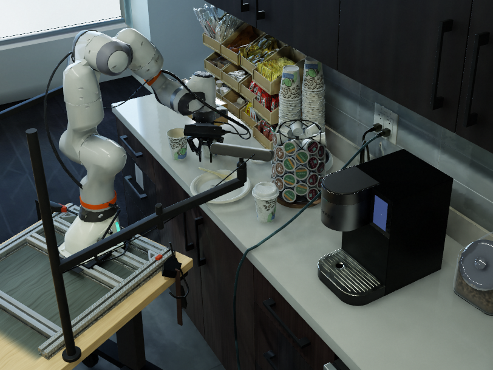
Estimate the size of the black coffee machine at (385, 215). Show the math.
Actual size ≈ 41.7 cm
Endpoints: (382, 297), (388, 153)
Size in the image = √((388 − 382)² + (297 − 153)²) = 144 px
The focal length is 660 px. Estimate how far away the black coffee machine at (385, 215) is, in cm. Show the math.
Distance from the camera = focal length × actual size ÷ size in the image = 660 × 41.7 ÷ 144 = 191.1 cm
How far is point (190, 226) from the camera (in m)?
2.59
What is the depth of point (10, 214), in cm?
383.0
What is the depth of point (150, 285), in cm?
207.3
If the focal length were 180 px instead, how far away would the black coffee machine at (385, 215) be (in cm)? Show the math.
Distance from the camera = focal length × actual size ÷ size in the image = 180 × 41.7 ÷ 144 = 52.1 cm
